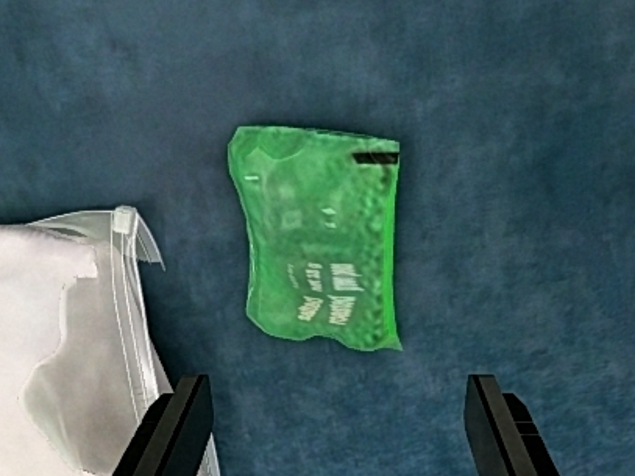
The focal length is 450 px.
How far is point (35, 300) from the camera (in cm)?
17.0
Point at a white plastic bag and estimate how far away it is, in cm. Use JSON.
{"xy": [99, 389], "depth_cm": 17.7}
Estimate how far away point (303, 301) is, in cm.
19.1
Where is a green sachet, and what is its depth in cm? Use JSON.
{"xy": [305, 284], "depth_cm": 18.8}
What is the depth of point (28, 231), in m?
0.178
